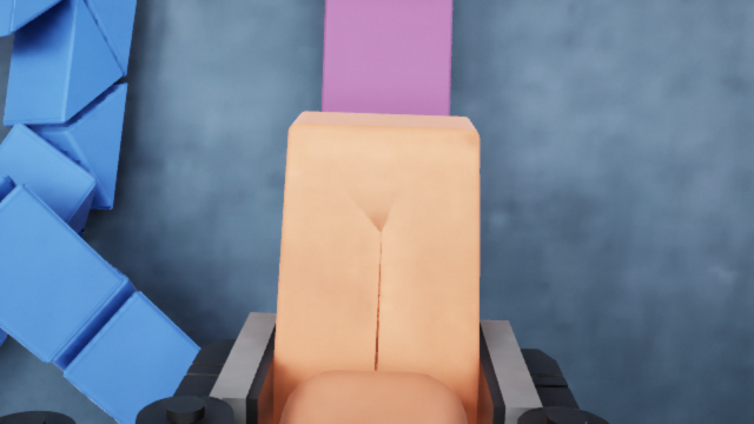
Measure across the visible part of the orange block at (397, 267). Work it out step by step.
Physical size ≈ 3.1 cm
Opposite edges: (279, 267), (479, 267)
Apparent size = 479 - 279 = 200 px
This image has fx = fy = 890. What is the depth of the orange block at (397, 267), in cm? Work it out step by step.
Distance = focal length * physical size / apparent size = 890 * 3.1 / 200 = 13.8 cm
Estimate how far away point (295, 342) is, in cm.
13.3
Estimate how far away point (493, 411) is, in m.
0.118
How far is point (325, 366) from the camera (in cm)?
13.3
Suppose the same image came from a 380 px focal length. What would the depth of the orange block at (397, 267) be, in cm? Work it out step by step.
Distance = focal length * physical size / apparent size = 380 * 3.1 / 200 = 5.9 cm
